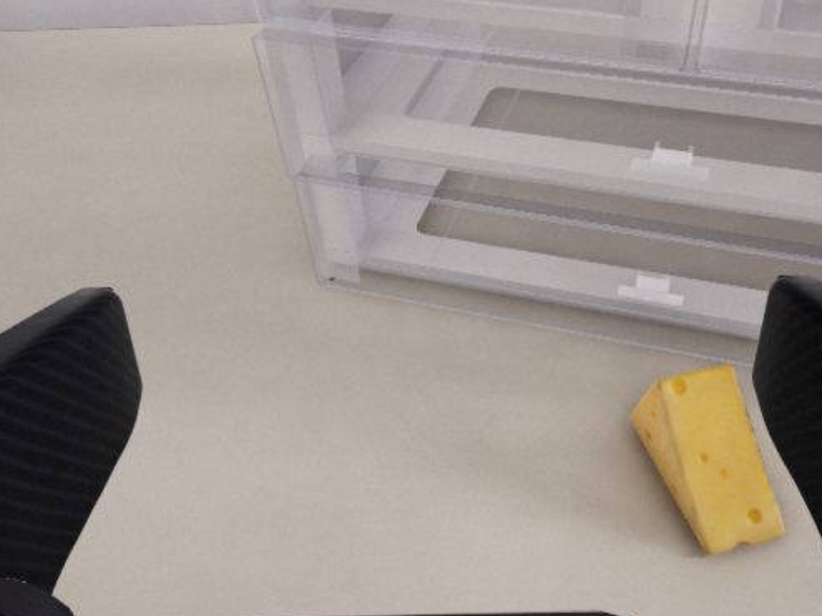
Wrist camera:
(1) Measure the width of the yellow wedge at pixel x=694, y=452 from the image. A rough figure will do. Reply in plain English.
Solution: The span of the yellow wedge at pixel x=694, y=452 from edge to edge is 0.04 m.
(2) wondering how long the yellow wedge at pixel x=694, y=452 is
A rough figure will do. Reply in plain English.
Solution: At its longest, the yellow wedge at pixel x=694, y=452 measures roughly 0.07 m.
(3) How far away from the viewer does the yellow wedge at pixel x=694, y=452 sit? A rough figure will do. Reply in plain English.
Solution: The estimated depth of the yellow wedge at pixel x=694, y=452 from the camera is 0.31 m.
